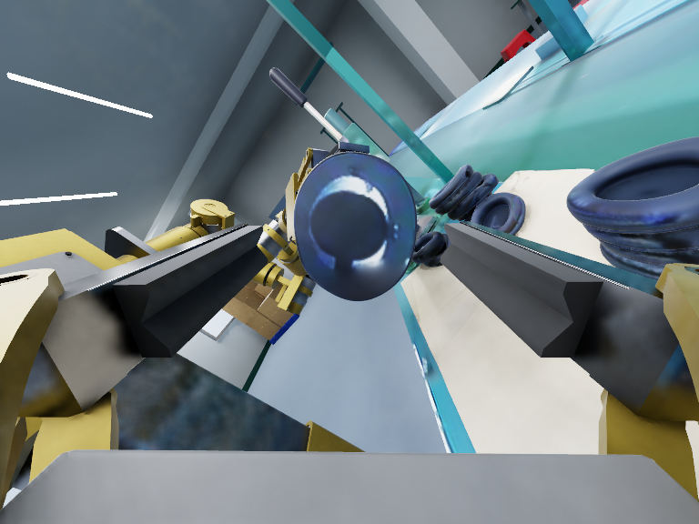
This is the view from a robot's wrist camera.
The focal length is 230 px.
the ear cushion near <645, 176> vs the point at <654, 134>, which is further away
Looks like the point at <654, 134>.

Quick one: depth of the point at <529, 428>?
Maybe 19.7 cm.

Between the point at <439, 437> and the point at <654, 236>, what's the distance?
Straight line: 116.1 cm.

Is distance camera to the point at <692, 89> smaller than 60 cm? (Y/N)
Y

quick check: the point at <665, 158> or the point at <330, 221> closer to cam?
The point at <330, 221>, it seems.

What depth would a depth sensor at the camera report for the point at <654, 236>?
It's roughly 16.2 cm from the lens.

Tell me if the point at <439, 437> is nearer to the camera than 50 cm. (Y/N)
N

